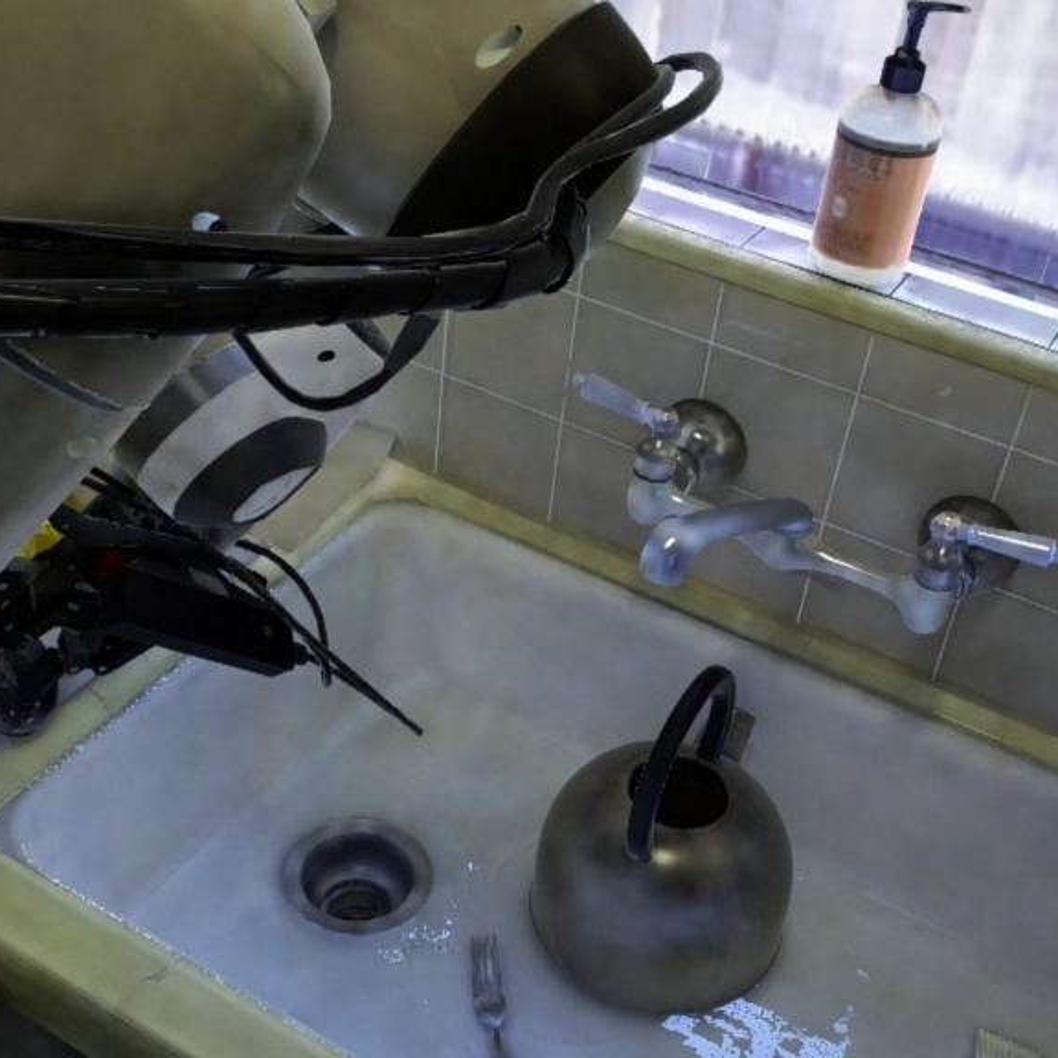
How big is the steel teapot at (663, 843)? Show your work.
Physical span: about 19.6 cm
Edge pixels: (595, 758), (767, 973)
Span in the image = sqrt((767 - 595)^2 + (973 - 758)^2) = 275 px
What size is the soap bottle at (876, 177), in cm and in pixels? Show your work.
Physical span: about 12.6 cm
Edge pixels: (851, 282), (898, 93)
Span in the image = sqrt((898 - 851)^2 + (282 - 93)^2) = 195 px
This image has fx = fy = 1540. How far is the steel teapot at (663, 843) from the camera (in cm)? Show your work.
Depth = focal length * physical span / span in the image = 1540 * 19.6 / 275 = 109.8 cm
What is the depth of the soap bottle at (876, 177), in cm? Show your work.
Depth = focal length * physical span / span in the image = 1540 * 12.6 / 195 = 99.5 cm
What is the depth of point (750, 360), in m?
1.097
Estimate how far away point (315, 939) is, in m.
1.126
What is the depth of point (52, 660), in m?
1.008
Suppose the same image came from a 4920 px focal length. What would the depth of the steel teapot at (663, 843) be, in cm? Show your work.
Depth = focal length * physical span / span in the image = 4920 * 19.6 / 275 = 350.7 cm
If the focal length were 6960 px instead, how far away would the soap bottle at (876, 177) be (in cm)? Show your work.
Depth = focal length * physical span / span in the image = 6960 * 12.6 / 195 = 449.7 cm
